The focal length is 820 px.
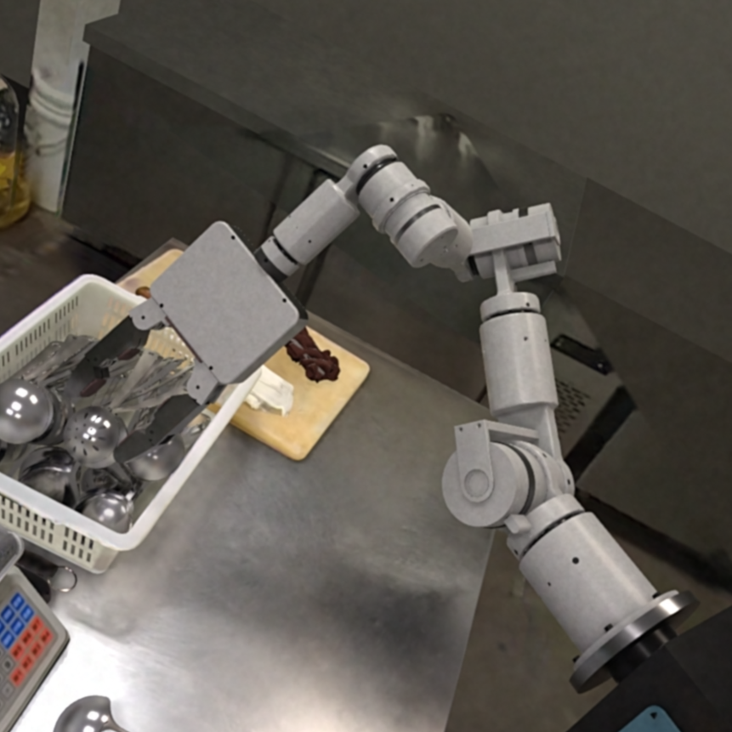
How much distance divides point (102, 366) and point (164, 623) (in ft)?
1.092

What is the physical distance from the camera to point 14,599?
904 millimetres

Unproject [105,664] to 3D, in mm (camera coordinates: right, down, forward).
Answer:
(-307, 353, 977)

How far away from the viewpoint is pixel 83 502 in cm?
103.6

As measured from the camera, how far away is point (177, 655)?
1.018 m

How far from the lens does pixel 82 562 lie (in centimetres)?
105.0

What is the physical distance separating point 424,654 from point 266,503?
32.1 centimetres

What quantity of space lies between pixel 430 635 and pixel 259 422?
43.1 centimetres

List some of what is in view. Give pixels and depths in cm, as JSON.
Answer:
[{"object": "silver slotted ladle", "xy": [95, 411], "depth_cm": 102.4}, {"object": "metal ladle", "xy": [67, 461], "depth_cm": 107.4}, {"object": "brown cloth", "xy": [304, 352], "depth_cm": 147.2}]

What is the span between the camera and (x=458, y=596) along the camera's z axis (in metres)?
1.251

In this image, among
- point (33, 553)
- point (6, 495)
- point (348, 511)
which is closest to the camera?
point (6, 495)

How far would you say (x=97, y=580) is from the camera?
3.457 ft

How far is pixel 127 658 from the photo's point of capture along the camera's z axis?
3.255 feet

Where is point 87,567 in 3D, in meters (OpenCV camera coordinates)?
(-0.354, 0.256, 1.054)

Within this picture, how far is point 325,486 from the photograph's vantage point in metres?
1.319

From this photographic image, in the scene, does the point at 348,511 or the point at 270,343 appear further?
the point at 348,511

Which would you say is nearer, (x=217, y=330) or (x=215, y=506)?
(x=217, y=330)

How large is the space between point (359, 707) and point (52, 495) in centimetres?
46.9
